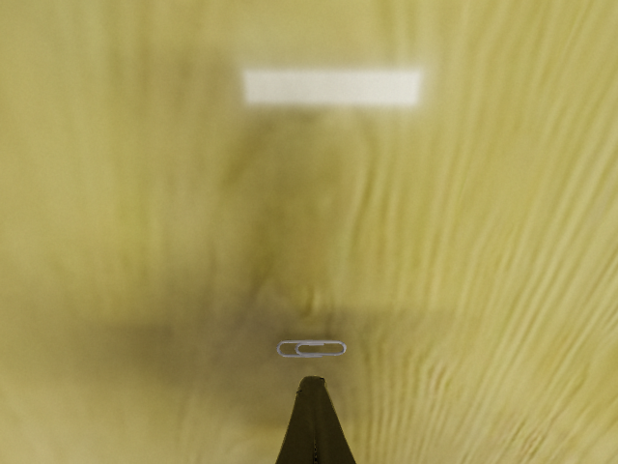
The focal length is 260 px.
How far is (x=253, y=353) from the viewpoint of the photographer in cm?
10.9

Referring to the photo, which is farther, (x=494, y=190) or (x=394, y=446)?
(x=394, y=446)

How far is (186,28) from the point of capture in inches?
2.61

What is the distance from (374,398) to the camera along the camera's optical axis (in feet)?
0.40

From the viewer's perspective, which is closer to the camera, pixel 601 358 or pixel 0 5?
pixel 0 5

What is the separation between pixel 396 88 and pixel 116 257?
106 mm

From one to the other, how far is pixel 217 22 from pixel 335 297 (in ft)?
0.30

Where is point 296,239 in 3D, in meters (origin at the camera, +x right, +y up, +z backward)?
(-0.004, -0.002, -0.089)

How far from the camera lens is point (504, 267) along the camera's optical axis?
95 millimetres

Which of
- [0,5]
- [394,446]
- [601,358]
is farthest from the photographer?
[394,446]

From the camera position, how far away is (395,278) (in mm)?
96

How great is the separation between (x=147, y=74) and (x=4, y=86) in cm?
3.9

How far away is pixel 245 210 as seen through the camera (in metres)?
0.09

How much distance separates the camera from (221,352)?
0.11m

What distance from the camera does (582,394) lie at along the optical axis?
122 mm

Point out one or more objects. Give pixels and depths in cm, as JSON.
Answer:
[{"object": "white paper clip", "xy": [299, 354], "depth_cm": 10.7}]

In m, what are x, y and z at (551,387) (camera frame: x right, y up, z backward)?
(0.113, -0.072, -0.120)

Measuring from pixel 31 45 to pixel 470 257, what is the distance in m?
0.14
